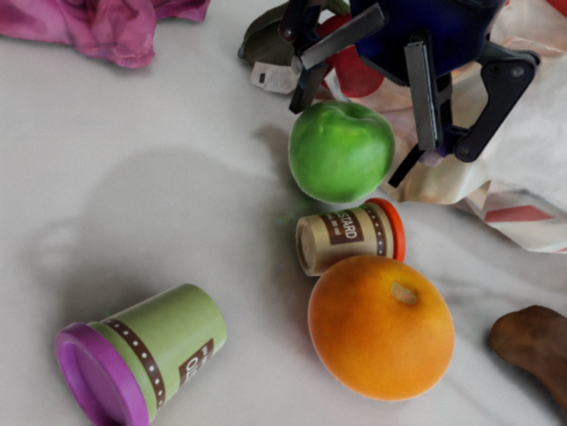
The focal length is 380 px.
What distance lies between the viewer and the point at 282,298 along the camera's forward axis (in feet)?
0.748

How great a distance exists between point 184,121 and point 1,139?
0.404 ft

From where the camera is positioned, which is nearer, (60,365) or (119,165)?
(60,365)

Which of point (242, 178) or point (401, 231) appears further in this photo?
point (242, 178)

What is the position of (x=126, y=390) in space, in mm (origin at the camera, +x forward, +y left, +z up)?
(128, 54, -61)

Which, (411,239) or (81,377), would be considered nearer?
(81,377)

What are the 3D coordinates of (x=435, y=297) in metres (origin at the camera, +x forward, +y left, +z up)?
(0.184, -0.075, -0.041)

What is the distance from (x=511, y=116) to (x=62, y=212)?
285 mm

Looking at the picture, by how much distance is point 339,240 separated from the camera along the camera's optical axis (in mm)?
220

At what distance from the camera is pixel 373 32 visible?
212 millimetres

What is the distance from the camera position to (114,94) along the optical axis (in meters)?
0.303

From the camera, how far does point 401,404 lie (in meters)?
0.207

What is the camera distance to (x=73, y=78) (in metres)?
0.301

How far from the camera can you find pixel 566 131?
9.79 inches

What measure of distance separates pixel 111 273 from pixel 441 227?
0.256m

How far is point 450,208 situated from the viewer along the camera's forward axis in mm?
342

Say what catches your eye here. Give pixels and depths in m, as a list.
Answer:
- green toy fruit (360,154): 0.245 m
- orange (385,323): 0.168 m

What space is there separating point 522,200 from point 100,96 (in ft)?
1.064
